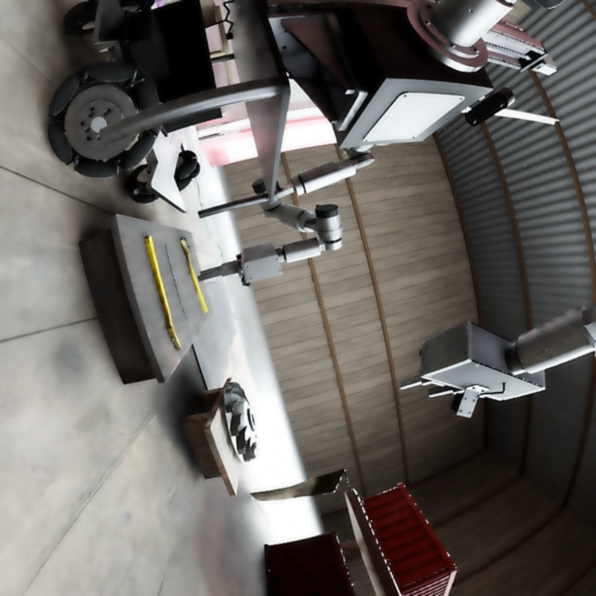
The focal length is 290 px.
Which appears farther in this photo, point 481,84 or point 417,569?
point 417,569

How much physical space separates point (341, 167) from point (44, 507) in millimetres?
956

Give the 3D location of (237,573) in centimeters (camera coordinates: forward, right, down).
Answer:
(46.9, -14.3, 65.2)

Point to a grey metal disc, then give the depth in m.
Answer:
[244,435], 0.596 m

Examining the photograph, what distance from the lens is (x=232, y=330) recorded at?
156.5 centimetres

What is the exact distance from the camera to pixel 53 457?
19.2 centimetres

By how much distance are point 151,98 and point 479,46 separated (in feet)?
1.649

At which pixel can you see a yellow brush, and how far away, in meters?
(185,253), 0.635 meters

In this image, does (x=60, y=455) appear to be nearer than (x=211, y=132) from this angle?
Yes

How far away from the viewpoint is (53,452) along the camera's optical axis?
0.639 feet

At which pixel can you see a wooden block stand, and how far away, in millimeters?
(209,431), 494 millimeters

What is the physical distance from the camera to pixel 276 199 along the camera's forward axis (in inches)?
32.59

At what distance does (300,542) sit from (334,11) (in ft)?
4.654

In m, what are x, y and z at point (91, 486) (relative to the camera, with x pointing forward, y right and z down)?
(0.227, -0.235, 0.215)

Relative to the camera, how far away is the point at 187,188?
1229 millimetres

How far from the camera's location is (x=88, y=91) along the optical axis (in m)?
0.238

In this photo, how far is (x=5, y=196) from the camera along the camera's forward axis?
189mm

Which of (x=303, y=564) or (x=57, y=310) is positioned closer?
(x=57, y=310)

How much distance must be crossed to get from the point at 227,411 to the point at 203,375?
0.247m

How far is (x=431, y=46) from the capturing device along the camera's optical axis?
0.284 meters
